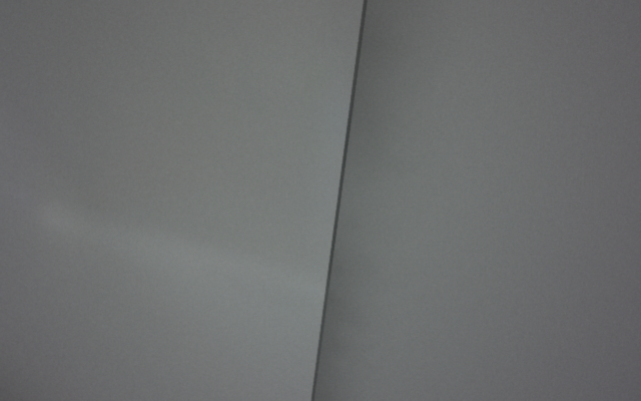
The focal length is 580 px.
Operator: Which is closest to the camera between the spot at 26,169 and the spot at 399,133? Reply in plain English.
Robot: From the camera's viewpoint, the closer of the spot at 26,169 and the spot at 399,133 is the spot at 399,133.
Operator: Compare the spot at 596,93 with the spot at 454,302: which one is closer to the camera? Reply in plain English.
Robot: In the comparison between the spot at 596,93 and the spot at 454,302, the closer to the camera is the spot at 596,93.
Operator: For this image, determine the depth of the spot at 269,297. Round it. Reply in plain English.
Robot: The z-distance from the camera to the spot at 269,297 is 123cm.
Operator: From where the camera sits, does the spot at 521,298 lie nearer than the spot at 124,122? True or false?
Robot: true
